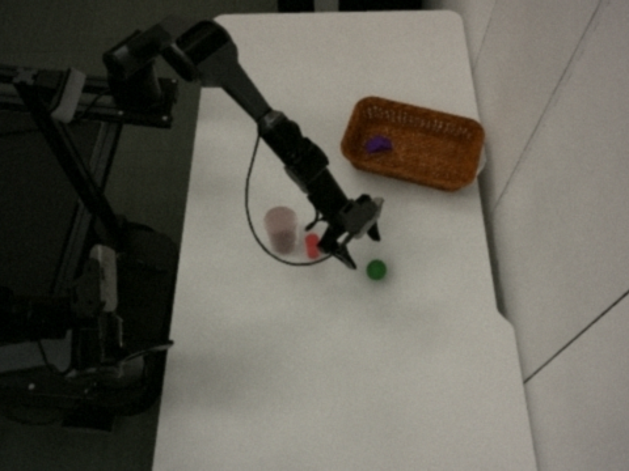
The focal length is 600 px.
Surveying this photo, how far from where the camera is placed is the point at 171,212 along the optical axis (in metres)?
2.148

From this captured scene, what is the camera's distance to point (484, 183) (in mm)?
1370

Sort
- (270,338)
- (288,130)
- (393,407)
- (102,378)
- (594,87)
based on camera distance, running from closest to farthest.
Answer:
(594,87) → (102,378) → (288,130) → (393,407) → (270,338)

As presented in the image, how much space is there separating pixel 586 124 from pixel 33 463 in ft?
5.585

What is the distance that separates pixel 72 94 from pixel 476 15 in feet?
3.226

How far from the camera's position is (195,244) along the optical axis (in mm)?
1258

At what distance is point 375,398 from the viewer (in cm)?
108.6

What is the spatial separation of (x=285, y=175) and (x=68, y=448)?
107.4 centimetres

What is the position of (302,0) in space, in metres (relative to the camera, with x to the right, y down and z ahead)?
(-0.041, -0.806, 2.056)

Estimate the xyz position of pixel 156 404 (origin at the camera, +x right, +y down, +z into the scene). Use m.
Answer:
(-0.469, 0.506, 1.820)

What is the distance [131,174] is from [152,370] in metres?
0.821

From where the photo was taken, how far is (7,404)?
162.1 cm

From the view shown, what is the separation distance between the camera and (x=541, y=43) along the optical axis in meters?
1.022

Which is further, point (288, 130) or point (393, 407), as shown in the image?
point (393, 407)

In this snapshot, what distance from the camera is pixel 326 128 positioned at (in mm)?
1395

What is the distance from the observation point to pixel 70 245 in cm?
122.9

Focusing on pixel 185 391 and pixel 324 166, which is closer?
pixel 324 166

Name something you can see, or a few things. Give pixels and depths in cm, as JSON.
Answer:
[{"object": "clear cup", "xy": [282, 223], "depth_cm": 123.6}, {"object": "brown basket", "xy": [472, 145], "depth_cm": 131.0}]
